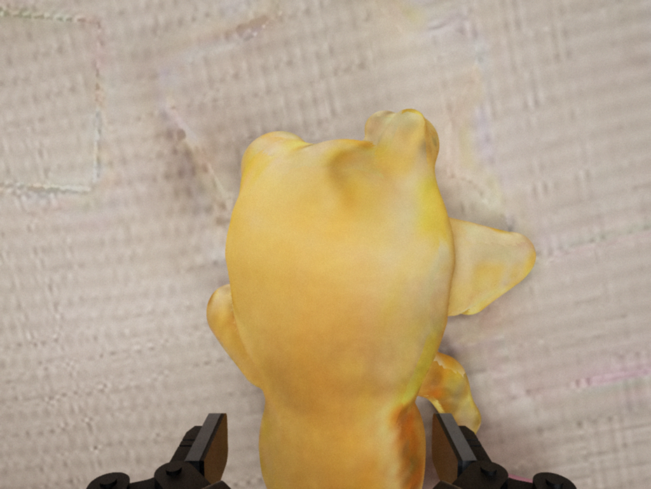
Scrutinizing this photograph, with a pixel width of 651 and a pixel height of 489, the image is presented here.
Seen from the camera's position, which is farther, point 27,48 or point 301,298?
point 27,48

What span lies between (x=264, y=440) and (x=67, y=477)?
16.1 centimetres

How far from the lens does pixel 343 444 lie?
0.666ft

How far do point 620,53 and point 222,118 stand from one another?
22.3 cm

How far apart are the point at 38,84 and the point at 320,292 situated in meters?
0.215

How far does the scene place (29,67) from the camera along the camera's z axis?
27.1 cm

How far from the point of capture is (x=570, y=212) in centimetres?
27.1

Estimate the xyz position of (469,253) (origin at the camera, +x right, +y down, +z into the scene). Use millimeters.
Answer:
(68, 4, 225)

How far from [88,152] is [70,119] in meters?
0.021

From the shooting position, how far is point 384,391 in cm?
19.8

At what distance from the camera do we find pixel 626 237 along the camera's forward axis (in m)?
0.272

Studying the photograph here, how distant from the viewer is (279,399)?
21.0 cm

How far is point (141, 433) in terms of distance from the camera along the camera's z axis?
294 mm

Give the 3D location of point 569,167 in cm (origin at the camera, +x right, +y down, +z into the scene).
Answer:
(13.8, -4.3, 26.8)

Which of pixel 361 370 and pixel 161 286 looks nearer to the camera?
pixel 361 370

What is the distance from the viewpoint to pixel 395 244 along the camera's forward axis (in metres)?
0.185

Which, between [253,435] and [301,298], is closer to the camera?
[301,298]
